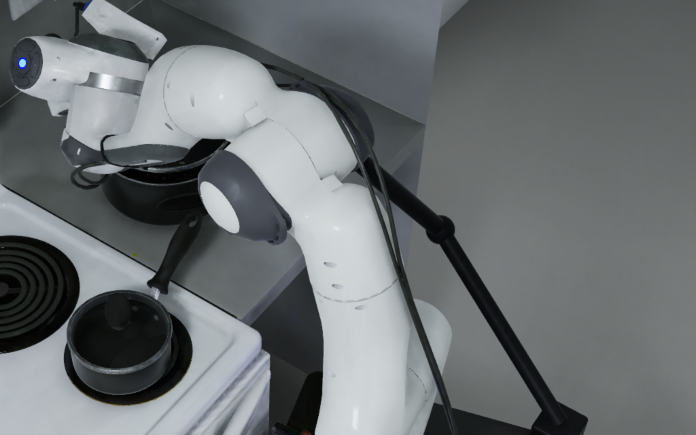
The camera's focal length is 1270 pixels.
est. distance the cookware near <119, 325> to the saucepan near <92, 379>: 0.10 m
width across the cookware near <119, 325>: 0.15 m
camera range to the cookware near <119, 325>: 1.78 m
